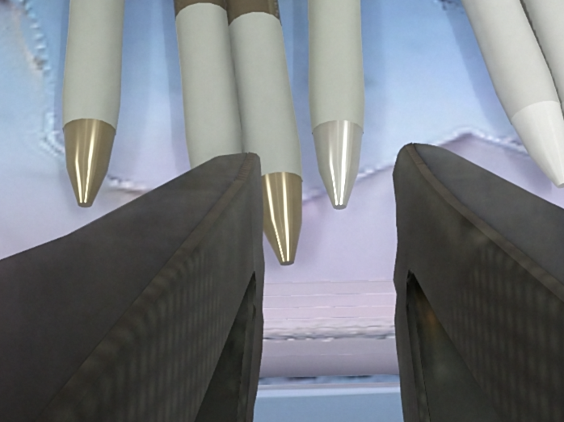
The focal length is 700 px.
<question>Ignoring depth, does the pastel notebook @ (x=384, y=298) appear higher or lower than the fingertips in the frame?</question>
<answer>Lower</answer>
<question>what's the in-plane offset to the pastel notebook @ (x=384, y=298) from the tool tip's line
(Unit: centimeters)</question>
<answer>Right: 1.2 centimeters, then down: 4.5 centimeters</answer>
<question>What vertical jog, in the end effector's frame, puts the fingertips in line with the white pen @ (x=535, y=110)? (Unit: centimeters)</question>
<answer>Down: 1.4 centimeters</answer>
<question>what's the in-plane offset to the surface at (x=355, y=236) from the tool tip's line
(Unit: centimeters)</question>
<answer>Right: 0.6 centimeters, then down: 3.2 centimeters</answer>
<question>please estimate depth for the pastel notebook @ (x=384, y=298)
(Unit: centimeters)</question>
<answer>Roughly 13.1 centimeters</answer>
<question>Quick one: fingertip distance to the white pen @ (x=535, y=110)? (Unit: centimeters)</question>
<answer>Roughly 6.4 centimeters</answer>
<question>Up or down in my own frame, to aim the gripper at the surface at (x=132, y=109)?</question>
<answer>Down</answer>
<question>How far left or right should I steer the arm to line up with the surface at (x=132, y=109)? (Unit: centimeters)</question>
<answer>Left: 3.7 centimeters</answer>
